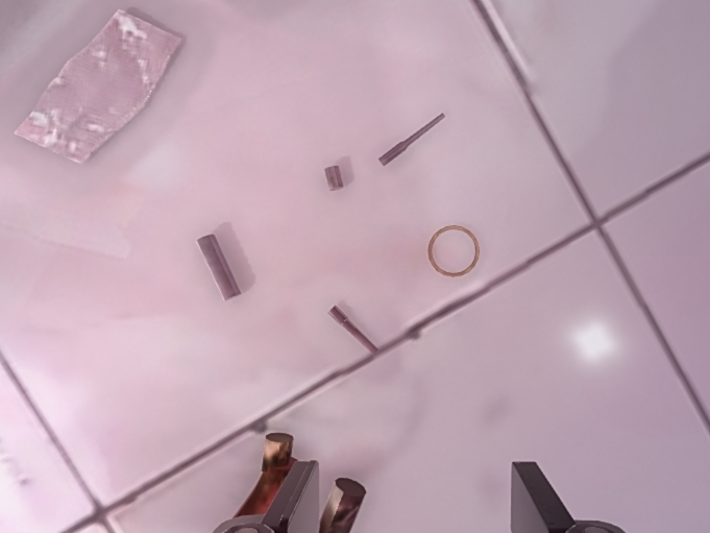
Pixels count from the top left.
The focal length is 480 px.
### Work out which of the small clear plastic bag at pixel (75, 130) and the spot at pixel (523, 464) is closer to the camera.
the spot at pixel (523, 464)

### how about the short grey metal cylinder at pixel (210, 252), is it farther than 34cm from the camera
no

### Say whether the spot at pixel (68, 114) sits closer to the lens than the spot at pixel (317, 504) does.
no

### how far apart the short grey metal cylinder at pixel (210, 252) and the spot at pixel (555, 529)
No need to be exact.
19cm

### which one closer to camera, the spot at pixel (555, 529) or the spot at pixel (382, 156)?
the spot at pixel (555, 529)

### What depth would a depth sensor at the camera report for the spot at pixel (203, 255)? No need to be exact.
24cm

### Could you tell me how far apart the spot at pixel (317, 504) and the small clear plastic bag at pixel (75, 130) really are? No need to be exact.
22cm

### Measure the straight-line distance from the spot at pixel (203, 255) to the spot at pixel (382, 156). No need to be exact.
10cm

